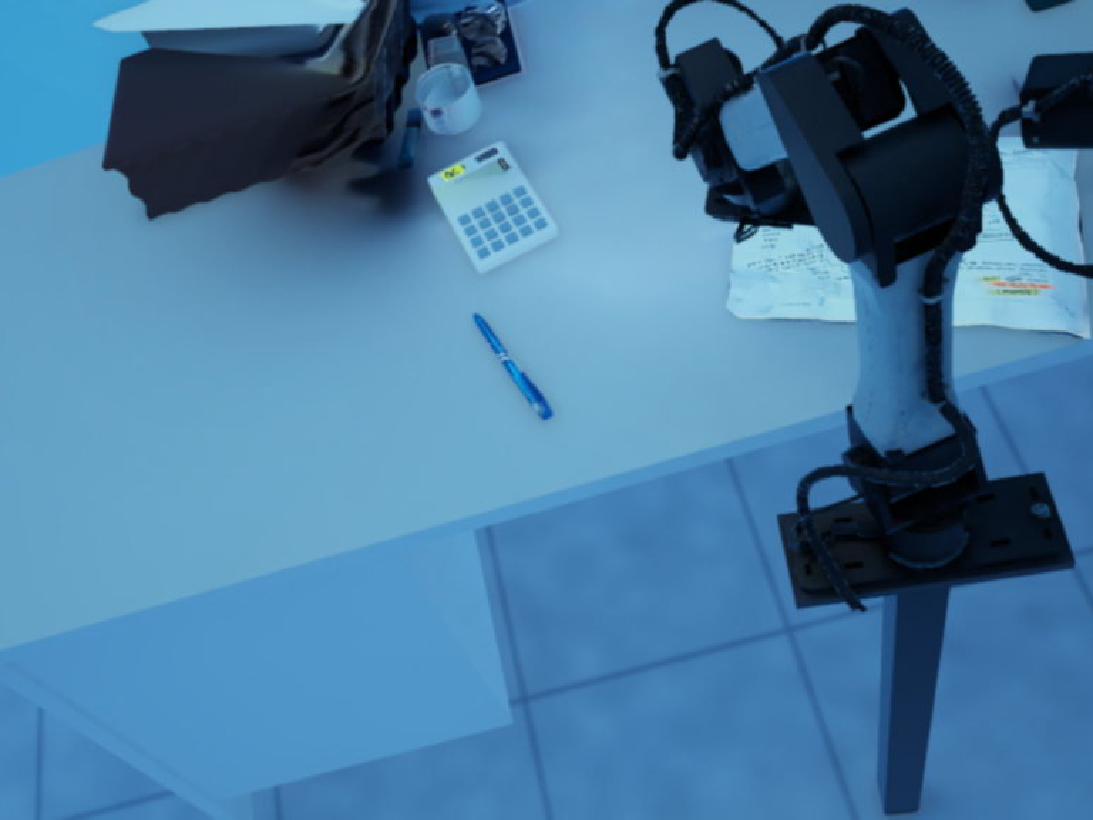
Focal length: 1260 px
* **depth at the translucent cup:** 1.42 meters
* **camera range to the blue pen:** 1.18 meters
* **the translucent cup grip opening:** 0.06 meters
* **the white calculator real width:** 0.09 meters
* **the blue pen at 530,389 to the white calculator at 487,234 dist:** 0.20 meters
